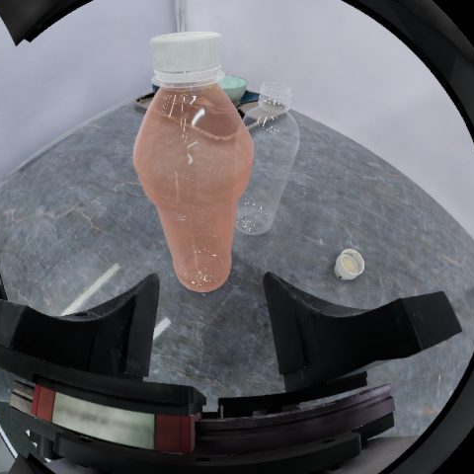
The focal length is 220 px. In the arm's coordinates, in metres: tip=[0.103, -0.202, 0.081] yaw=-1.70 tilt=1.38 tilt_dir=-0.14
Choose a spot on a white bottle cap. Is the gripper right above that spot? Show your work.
White bottle cap: at (208, 46)
Going straight down, the gripper lands at: (212, 309)
Error right in the picture ≈ -0.001 m
Error up in the picture ≈ 0.035 m
Picture right, in the arm's axes = (cos(yaw), sin(yaw)) = (cos(-1.70), sin(-1.70)) = (-0.129, -0.992)
Picture up, in the arm's axes = (-sin(yaw), cos(yaw)) = (0.992, -0.129)
Move = error right × picture right + error up × picture up = -0.001 × (-0.129, -0.992) + 0.035 × (0.992, -0.129) = (0.035, -0.004) m
New position = tip + move = (0.103, -0.202) + (0.035, -0.004) = (0.138, -0.206) m
Length of the move = √(0.035² + (-0.004)²) = 0.035 m
Lined up (within 0.02 m)? 0.035 ≥ 0.02, so no
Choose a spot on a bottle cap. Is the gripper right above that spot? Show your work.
Bottle cap: at (349, 261)
Going straight down, the gripper lands at: (212, 309)
Error right in the picture ≈ 0.169 m
Error up in the picture ≈ 0.043 m
Picture right, in the arm's axes = (cos(yaw), sin(yaw)) = (cos(-1.70), sin(-1.70)) = (-0.129, -0.992)
Picture up, in the arm's axes = (-sin(yaw), cos(yaw)) = (0.992, -0.129)
Move = error right × picture right + error up × picture up = 0.169 × (-0.129, -0.992) + 0.043 × (0.992, -0.129) = (0.021, -0.173) m
New position = tip + move = (0.103, -0.202) + (0.021, -0.173) = (0.124, -0.375) m
Length of the move = √(0.021² + (-0.173)²) = 0.174 m
Lined up (within 0.02 m)? 0.174 ≥ 0.02, so no
